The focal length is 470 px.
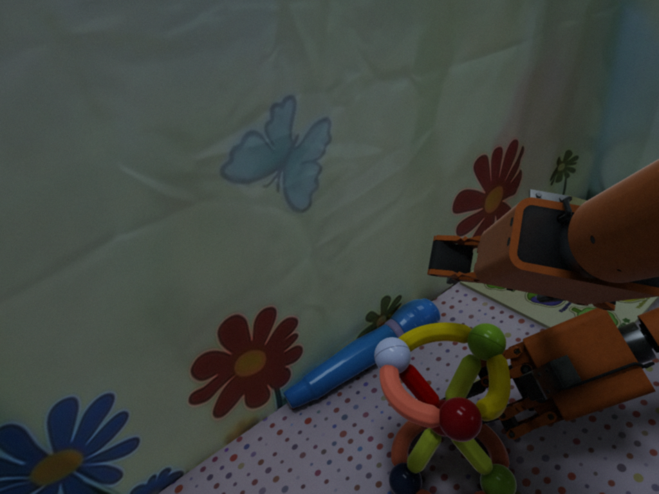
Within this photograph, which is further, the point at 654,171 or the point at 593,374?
the point at 593,374

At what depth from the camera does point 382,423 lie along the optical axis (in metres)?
0.58

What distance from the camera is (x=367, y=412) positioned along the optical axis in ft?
1.96

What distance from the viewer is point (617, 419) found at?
52.2 cm

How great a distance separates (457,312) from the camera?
69.7 centimetres

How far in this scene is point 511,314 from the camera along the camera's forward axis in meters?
0.67

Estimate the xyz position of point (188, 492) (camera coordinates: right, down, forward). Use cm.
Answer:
(-16.8, 29.3, 56.3)

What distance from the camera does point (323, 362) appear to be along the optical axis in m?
0.64

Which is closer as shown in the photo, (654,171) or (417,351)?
(654,171)

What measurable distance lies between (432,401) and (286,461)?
217 mm

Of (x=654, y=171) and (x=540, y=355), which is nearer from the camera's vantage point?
(x=654, y=171)

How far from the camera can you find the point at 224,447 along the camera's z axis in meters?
0.60

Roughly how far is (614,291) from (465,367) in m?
0.22

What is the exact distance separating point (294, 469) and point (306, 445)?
0.104 ft

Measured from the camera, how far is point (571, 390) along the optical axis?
44.3 centimetres

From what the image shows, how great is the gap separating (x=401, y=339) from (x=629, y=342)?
0.672 ft

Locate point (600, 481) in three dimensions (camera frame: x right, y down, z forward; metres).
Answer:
(0.274, 0.237, 0.476)

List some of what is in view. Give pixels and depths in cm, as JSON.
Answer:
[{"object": "yellow curved stick", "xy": [493, 402], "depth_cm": 39.1}, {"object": "green ball", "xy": [492, 342], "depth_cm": 43.1}, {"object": "blue toy", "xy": [351, 365], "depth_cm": 62.4}, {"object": "straight stick", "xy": [479, 460], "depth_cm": 46.7}]
